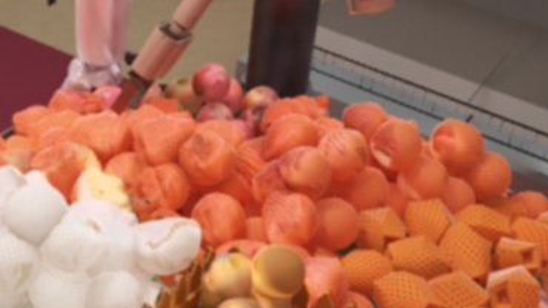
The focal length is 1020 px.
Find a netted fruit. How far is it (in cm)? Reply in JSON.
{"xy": [55, 162], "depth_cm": 171.6}
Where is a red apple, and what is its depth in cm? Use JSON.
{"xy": [209, 91], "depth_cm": 210.2}
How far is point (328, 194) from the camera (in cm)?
180.5
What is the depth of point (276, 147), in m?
1.741
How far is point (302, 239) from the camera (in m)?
1.621
